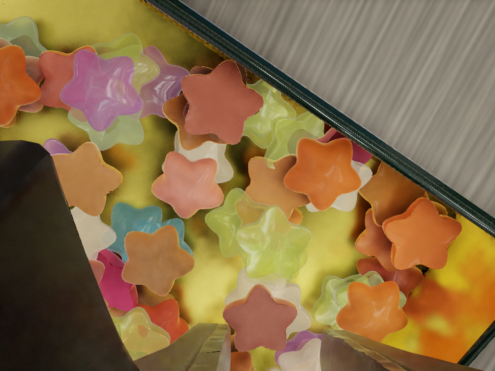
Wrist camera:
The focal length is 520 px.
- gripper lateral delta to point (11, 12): Left 2.7 in.
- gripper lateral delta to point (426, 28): Right 1.7 in.
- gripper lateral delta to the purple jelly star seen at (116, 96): Left 1.5 in.
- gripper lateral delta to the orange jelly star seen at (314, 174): Right 0.4 in.
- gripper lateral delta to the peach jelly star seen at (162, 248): Left 1.2 in.
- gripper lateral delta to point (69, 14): Left 2.1 in.
